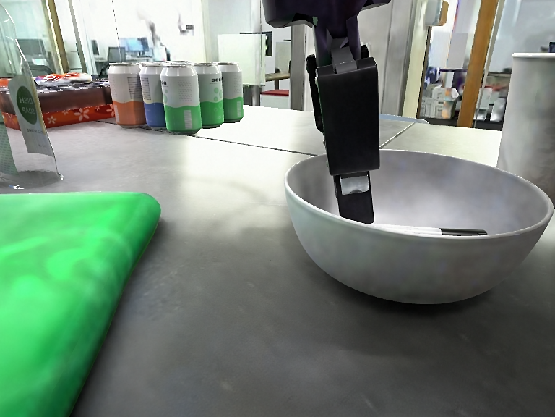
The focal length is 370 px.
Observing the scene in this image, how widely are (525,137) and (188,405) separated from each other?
14.91 inches

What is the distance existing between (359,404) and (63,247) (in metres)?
0.212

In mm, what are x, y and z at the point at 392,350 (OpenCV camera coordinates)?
(64, 79, 203)

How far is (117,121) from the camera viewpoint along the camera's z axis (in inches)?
28.98

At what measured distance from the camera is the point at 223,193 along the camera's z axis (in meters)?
0.418

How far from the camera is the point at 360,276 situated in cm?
21.2

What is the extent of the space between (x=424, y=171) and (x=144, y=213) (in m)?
0.249

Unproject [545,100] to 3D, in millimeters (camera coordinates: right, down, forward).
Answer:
(248, -99, 337)

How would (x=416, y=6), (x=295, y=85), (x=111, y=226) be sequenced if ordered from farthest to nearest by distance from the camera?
(x=295, y=85) > (x=416, y=6) > (x=111, y=226)

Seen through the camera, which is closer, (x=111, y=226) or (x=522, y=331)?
(x=522, y=331)

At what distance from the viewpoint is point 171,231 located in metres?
0.333

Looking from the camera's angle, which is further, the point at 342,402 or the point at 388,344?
the point at 388,344

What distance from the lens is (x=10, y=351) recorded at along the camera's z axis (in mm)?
169

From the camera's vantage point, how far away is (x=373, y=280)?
20.8cm

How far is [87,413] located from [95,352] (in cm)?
3.2

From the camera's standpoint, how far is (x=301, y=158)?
546mm

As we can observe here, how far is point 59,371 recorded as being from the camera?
0.543 ft
